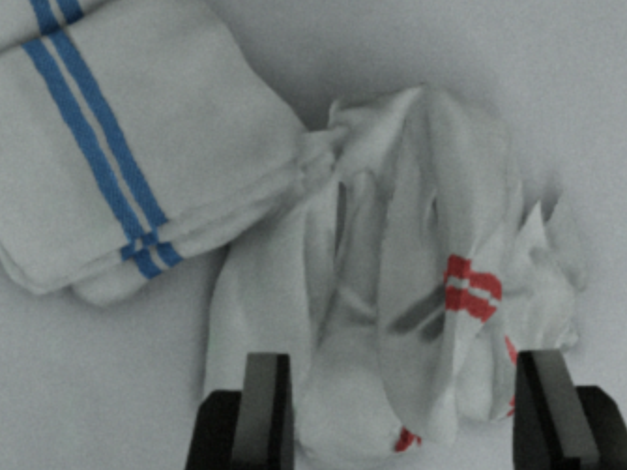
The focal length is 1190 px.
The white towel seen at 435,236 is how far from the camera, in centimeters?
64.4
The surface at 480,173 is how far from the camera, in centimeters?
59.2
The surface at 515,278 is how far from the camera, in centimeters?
66.6
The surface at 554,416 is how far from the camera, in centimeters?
16.1
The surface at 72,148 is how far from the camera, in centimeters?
65.4
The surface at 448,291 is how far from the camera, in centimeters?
59.1
